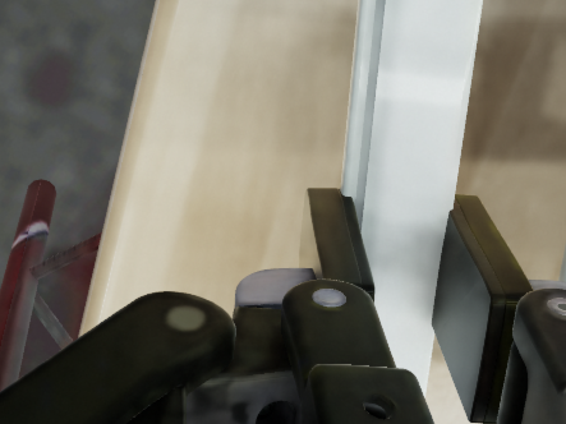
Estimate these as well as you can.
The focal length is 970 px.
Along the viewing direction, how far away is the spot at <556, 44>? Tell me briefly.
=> Its depth is about 264mm.
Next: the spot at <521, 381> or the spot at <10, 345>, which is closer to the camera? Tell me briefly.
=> The spot at <521, 381> is in front.
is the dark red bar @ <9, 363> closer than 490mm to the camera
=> No.
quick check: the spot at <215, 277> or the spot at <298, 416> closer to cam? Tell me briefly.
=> The spot at <298, 416> is the nearer one.
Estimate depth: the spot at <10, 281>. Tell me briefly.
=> I'd estimate 1011mm.
